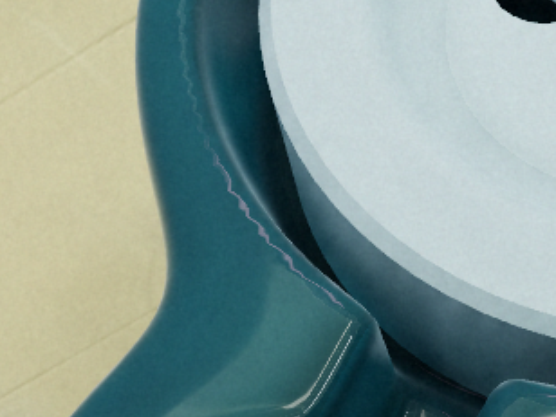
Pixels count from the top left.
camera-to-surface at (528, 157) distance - 116 mm
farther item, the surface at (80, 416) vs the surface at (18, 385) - the surface at (18, 385)
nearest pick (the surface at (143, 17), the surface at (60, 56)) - the surface at (143, 17)
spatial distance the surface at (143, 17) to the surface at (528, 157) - 47 mm
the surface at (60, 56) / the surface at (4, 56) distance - 19 mm
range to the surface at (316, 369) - 97 mm
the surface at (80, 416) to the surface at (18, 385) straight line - 214 mm
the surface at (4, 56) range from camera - 358 mm
